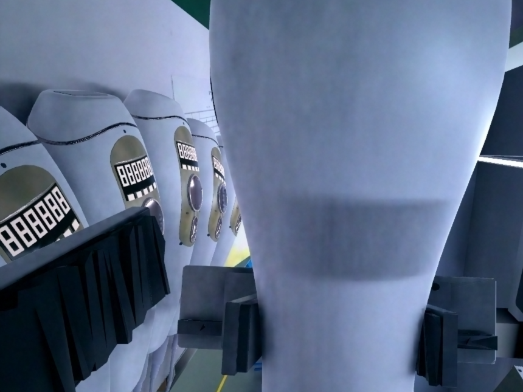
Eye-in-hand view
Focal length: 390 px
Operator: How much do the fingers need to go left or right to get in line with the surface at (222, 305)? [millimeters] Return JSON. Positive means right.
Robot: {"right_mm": -60}
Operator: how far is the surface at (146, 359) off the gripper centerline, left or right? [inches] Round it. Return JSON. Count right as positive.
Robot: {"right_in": -6}
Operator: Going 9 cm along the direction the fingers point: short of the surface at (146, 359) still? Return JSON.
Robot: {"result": true}
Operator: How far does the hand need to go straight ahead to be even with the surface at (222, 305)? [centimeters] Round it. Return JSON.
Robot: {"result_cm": 10}
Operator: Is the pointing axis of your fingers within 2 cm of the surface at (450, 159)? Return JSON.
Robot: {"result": false}
